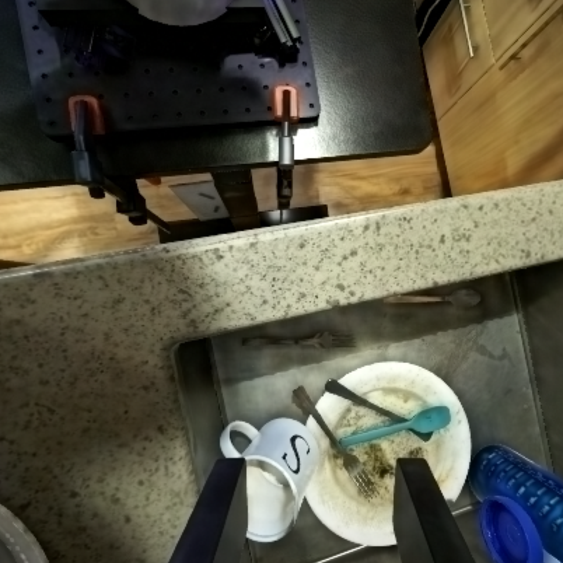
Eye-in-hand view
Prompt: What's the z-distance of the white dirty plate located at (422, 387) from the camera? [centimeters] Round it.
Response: 42 centimetres.

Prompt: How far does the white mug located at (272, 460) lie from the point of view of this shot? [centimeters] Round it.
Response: 32 centimetres.

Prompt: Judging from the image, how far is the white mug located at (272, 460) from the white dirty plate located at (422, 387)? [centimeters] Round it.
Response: 25 centimetres.

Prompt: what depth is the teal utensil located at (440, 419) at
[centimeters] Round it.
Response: 42 centimetres.

